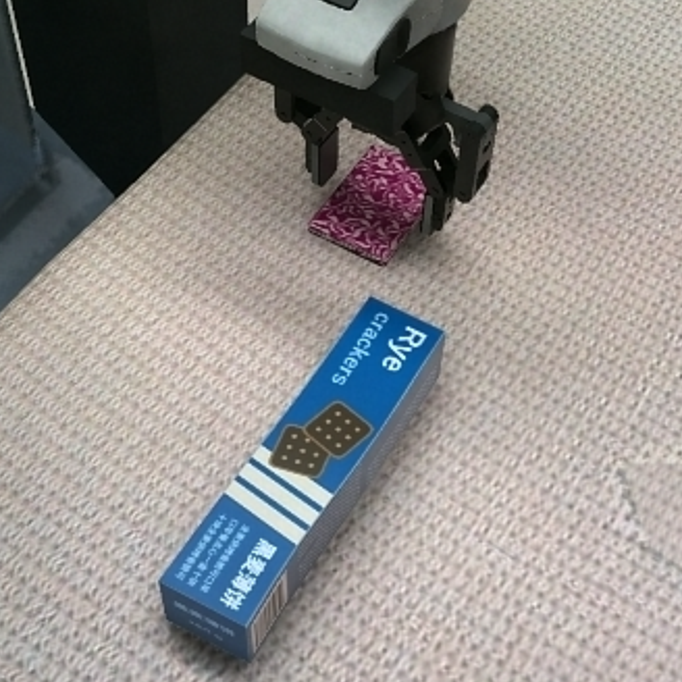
Edge to edge, the blue cracker box spans 6.2 cm.
From the lens, the blue cracker box is about 65.5 cm away.
The pink packet seen at (364, 217) lies at roughly 83.4 cm from the camera.
Measured end to end, the blue cracker box is approximately 21.1 cm.
